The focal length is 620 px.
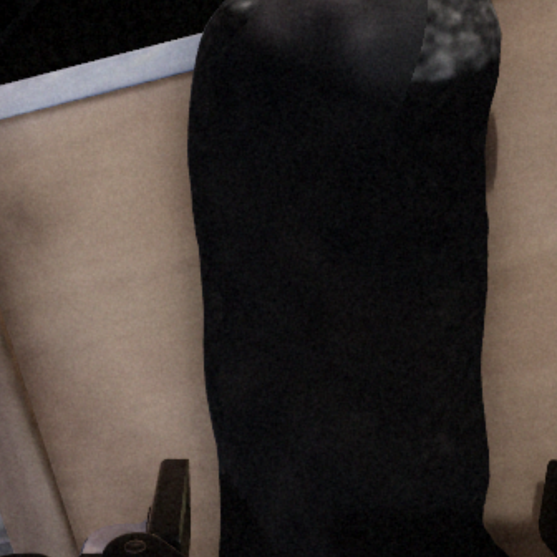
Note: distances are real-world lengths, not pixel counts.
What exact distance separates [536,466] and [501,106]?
0.103 m

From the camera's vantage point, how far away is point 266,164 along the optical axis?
14.8 centimetres

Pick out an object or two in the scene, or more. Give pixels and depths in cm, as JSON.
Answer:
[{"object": "black sock", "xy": [310, 67], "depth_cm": 13.7}]

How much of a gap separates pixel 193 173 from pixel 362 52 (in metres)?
0.046

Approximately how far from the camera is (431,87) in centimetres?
13.5

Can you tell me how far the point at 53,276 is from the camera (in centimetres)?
16.9

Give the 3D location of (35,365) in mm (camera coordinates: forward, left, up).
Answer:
(172, 71, -26)

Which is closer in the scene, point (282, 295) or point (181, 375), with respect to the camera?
point (282, 295)

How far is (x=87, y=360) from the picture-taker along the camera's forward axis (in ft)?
0.569

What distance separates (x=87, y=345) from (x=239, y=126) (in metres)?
0.075

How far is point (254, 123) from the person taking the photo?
14.4 cm

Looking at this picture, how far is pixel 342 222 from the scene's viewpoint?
15.3 cm

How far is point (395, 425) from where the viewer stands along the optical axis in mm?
157

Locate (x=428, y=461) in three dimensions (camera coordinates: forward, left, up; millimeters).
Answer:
(159, -37, -47)

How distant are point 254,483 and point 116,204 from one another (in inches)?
3.31

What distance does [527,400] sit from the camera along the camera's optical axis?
18.6cm
